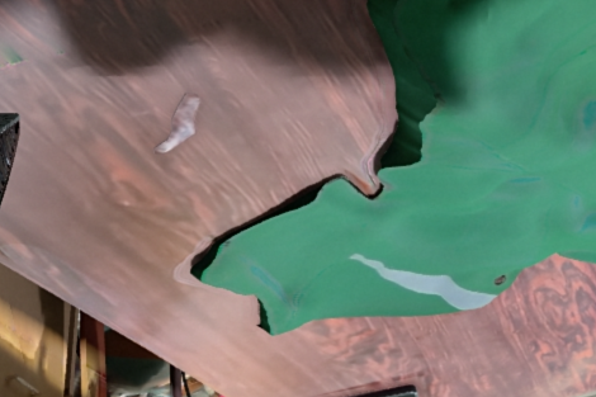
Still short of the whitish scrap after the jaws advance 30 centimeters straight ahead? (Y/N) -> N.
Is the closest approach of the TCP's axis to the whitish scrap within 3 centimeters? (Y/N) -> N.
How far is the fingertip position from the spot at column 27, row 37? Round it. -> Something like 22 centimeters.
